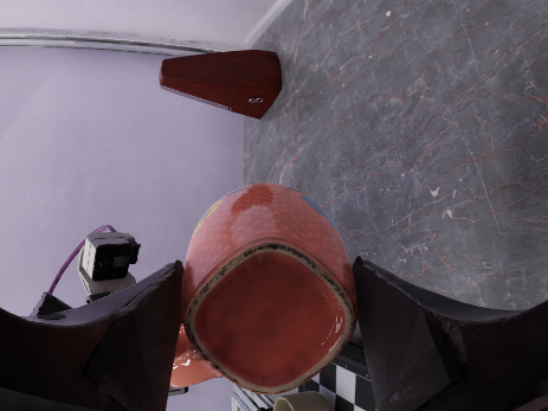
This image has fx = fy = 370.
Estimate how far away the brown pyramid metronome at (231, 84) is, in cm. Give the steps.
Real size ≈ 20.2 cm
Opposite edges: (161, 84), (281, 84)
Apparent size = 281 - 161 = 120 px
Distance from the camera = focal length * real size / apparent size = 370 * 20.2 / 120 = 62.3 cm
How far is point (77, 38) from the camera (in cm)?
72.2
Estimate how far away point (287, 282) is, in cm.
11.3
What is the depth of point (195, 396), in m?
0.776
